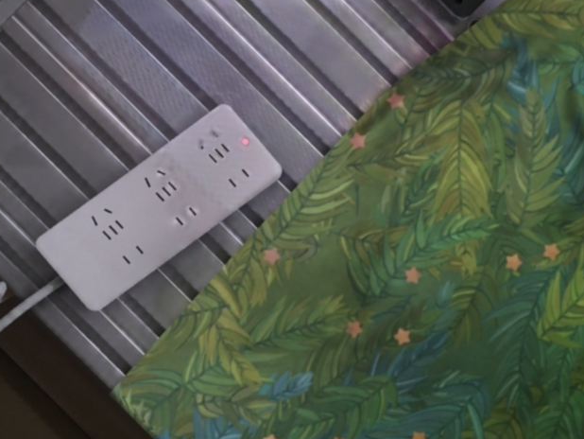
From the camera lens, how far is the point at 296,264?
165.7cm

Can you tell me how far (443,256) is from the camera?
5.448 feet

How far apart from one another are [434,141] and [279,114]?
128mm

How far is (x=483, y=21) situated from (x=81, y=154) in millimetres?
341

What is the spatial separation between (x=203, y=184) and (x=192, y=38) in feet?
0.414

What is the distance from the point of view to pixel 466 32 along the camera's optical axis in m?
1.635

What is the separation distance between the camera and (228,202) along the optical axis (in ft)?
5.348

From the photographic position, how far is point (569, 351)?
5.434 ft

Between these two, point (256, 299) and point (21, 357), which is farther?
point (21, 357)

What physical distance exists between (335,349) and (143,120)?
0.243 m

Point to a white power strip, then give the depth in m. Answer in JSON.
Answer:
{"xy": [203, 165], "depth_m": 1.631}

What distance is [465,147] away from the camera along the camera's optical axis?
1.663m

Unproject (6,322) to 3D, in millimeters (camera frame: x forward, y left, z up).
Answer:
(1636, 228, -82)

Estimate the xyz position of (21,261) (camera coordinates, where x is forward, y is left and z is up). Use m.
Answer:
(1.665, 0.220, -0.034)

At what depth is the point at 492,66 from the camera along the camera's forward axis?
164.2 centimetres

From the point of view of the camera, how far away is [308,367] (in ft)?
5.413
